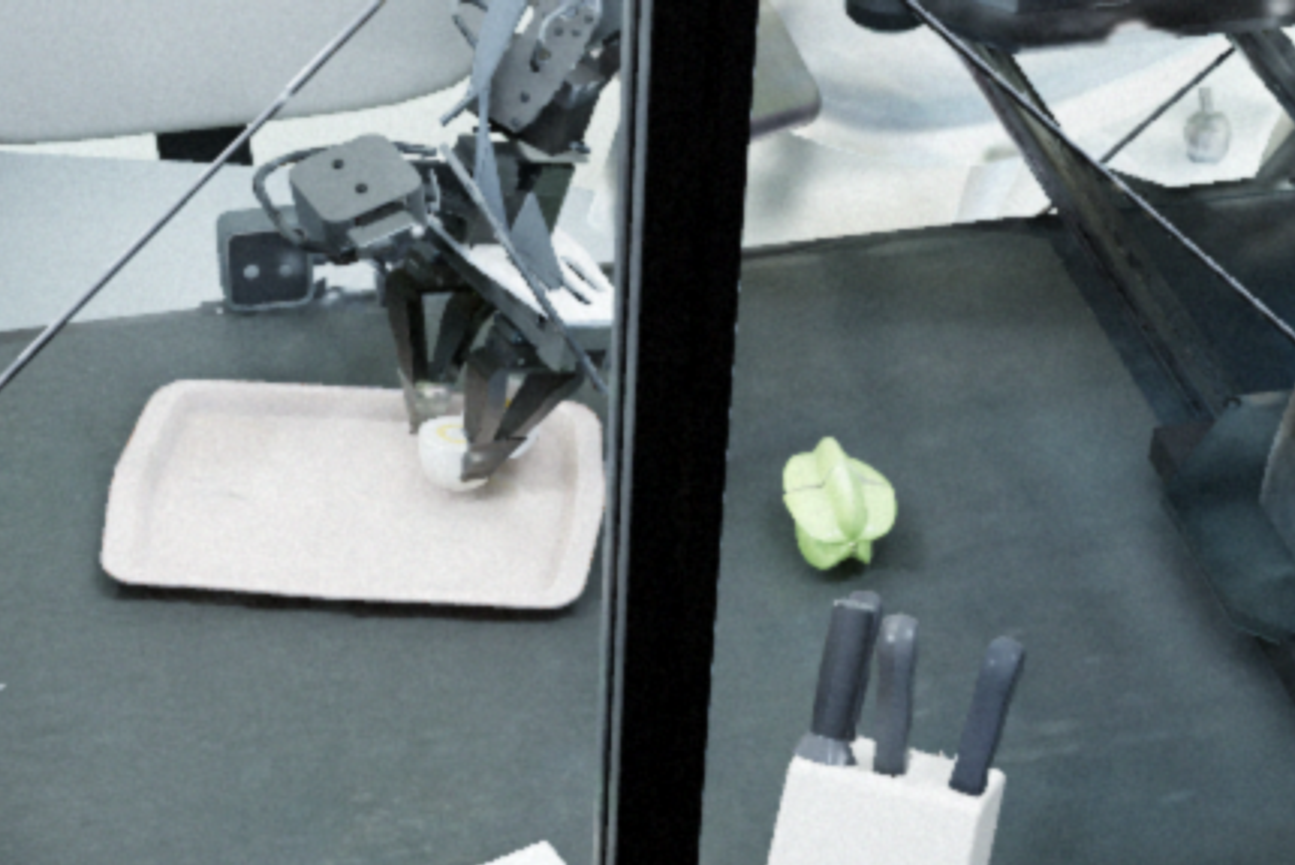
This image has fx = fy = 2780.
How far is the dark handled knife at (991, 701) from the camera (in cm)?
97.2
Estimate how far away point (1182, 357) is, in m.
1.358
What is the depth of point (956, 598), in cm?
124.9
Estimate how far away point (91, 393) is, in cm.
136.3
